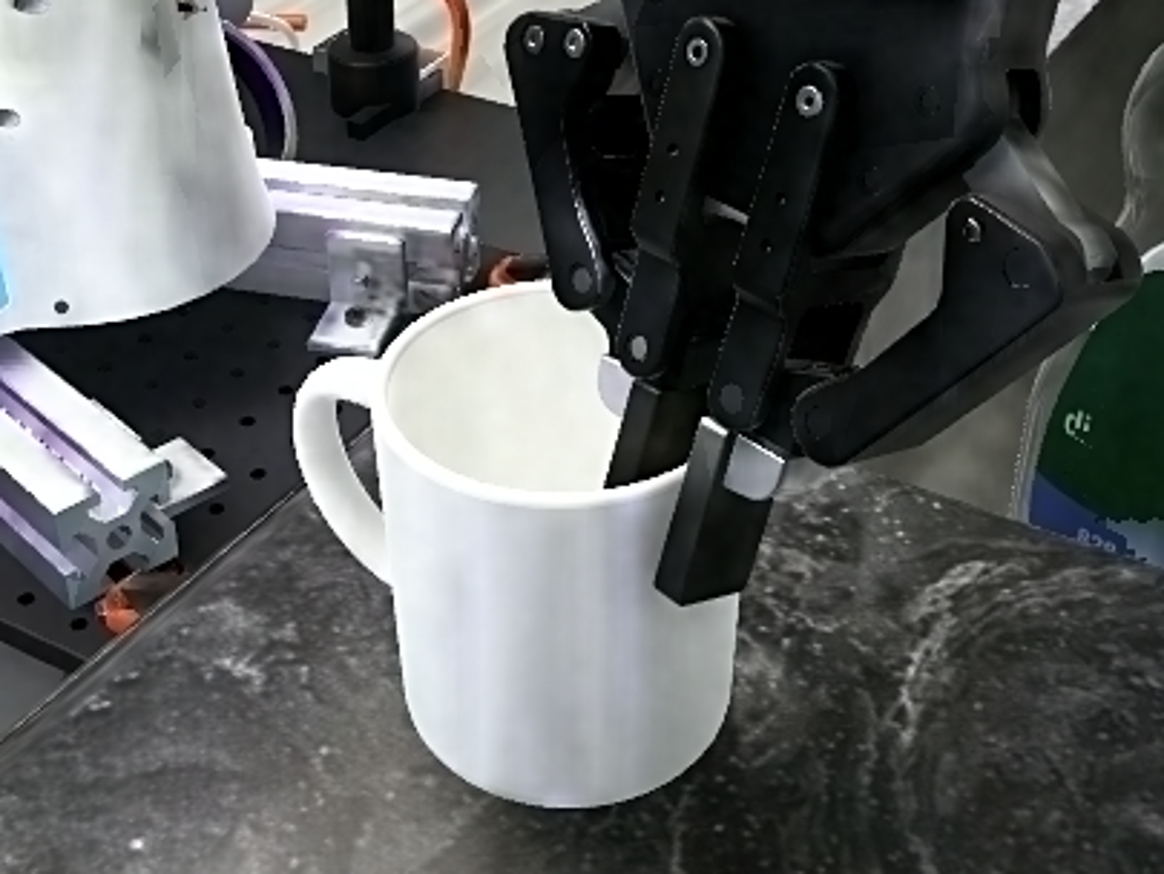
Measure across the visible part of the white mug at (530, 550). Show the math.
True size ≈ 11.0 cm
Edge pixels: (425, 315), (640, 795)
Size in the image = sqrt((640 - 425)^2 + (795 - 315)^2) = 526 px
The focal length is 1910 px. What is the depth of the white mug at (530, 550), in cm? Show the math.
Depth = focal length * true size / size in the image = 1910 * 11.0 / 526 = 39.9 cm
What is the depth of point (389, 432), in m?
0.371
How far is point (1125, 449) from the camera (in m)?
0.611
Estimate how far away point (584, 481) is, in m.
0.440
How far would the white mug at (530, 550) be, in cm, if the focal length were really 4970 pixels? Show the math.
Depth = focal length * true size / size in the image = 4970 * 11.0 / 526 = 103.9 cm
